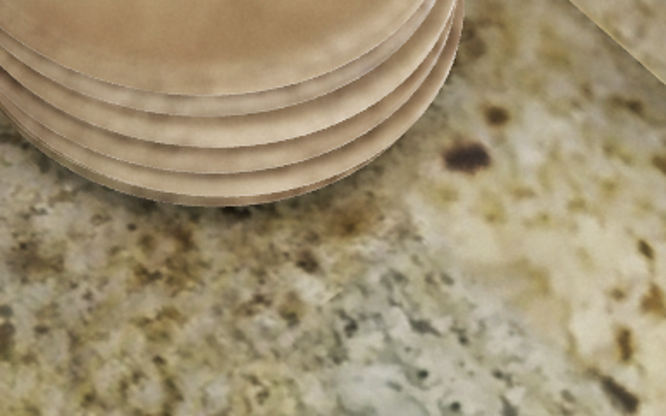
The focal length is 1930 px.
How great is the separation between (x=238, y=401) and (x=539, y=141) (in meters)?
0.16

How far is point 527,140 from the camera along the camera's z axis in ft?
2.33

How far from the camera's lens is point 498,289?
0.67 metres

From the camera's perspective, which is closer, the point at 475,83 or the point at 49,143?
the point at 49,143

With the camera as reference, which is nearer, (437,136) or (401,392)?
(401,392)

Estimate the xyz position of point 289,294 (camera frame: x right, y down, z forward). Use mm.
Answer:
(-15, 30, 665)

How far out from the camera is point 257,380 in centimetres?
64.5

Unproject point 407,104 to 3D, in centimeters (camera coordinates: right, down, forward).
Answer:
(2.6, -3.6, 67.1)

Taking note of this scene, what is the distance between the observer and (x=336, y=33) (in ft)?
2.05

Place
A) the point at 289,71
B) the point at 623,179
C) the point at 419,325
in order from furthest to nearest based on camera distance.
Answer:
the point at 623,179, the point at 419,325, the point at 289,71

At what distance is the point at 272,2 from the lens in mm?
630

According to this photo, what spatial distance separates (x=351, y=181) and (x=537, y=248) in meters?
0.07

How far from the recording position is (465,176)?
2.295ft

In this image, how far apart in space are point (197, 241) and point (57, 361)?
0.07 m

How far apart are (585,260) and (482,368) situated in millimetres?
60

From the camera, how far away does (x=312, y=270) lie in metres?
0.67

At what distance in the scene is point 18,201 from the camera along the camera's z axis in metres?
0.68

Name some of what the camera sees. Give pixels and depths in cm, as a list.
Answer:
- light brown round disc [333, 107]: 63.9 cm
